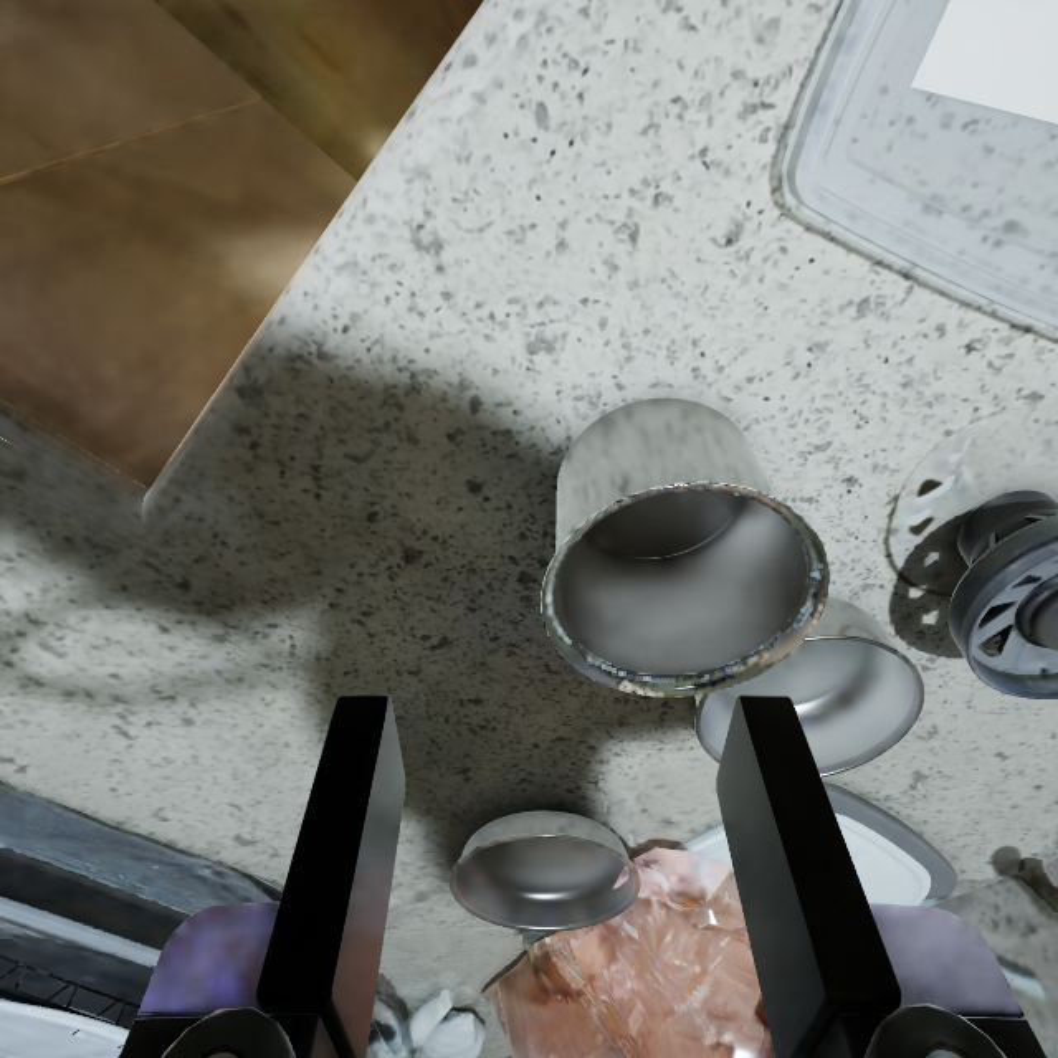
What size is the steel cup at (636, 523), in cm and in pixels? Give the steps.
Actual size ≈ 12.0 cm
Edge pixels: (575, 440), (751, 679)
Size in pixels = √((751 - 575)² + (679 - 440)²) = 297 px
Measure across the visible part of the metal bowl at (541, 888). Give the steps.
Actual size ≈ 12.6 cm
Edge pixels: (451, 871), (637, 871)
Size in pixels = 637 - 451 = 186 px
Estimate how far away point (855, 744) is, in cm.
38.0
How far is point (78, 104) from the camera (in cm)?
57.0
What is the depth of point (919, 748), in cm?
43.3
